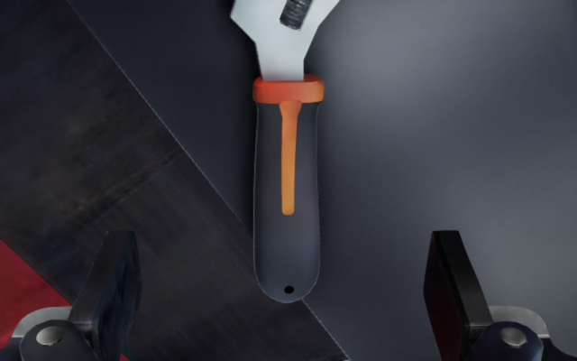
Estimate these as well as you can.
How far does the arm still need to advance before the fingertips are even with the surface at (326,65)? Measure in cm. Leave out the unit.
7
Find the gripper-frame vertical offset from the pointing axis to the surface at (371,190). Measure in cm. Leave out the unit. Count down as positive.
3
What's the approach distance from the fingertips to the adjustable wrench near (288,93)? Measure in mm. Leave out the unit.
58
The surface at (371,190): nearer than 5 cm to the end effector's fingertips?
No
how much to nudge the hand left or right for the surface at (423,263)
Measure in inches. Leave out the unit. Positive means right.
2
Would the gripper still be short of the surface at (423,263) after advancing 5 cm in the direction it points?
Yes
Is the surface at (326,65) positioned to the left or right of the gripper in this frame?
right
